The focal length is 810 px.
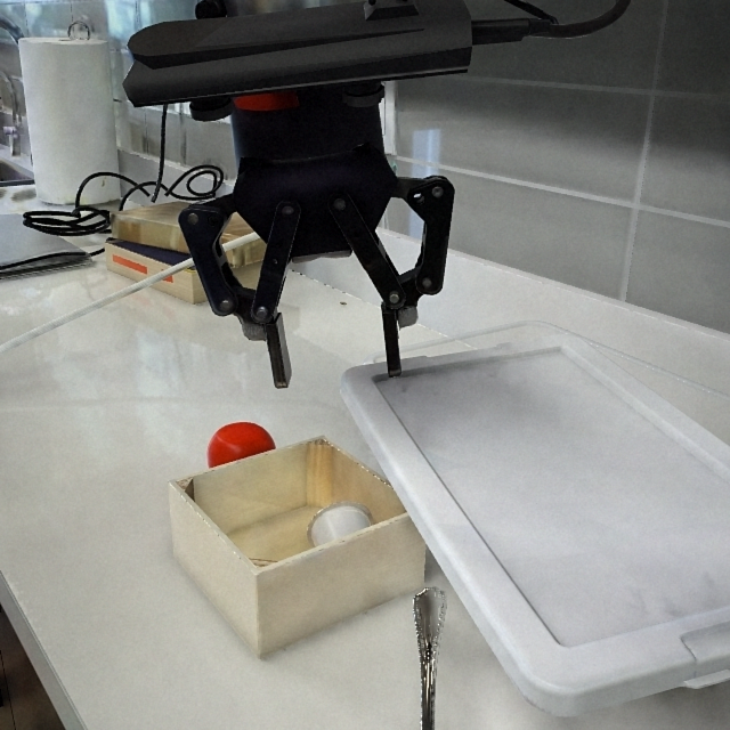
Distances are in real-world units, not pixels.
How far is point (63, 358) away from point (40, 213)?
21.30 inches

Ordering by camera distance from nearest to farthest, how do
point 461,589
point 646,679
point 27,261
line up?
point 646,679 → point 461,589 → point 27,261

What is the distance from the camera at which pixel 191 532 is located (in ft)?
1.831

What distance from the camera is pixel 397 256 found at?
109.7 centimetres

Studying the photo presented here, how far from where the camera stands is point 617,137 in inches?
31.61

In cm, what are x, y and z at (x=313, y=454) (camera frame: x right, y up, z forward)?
(-4.1, -7.0, 63.8)

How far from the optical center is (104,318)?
109.2 centimetres

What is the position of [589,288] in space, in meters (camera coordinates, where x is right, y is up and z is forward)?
(0.240, 0.083, 0.871)

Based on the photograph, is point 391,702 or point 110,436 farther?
point 110,436

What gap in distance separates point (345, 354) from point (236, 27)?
0.680 meters

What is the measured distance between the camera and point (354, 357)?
0.977m

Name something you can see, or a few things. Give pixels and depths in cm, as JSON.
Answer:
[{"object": "white lid", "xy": [601, 580], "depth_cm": 39.7}, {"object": "cream wooden crate", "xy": [232, 526], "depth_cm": 61.9}, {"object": "metal cake server", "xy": [426, 624], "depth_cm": 46.0}, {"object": "paper towel roll", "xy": [62, 107], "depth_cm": 168.6}, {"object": "laptop", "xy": [40, 245], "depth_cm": 138.6}, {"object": "white power cable", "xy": [104, 300], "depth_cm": 94.9}]

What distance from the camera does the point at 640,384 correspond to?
1.888 feet

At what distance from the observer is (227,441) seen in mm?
670

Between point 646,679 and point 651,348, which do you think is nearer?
point 646,679

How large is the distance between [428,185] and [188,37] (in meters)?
0.139

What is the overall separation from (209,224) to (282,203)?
0.041 m

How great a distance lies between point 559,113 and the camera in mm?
853
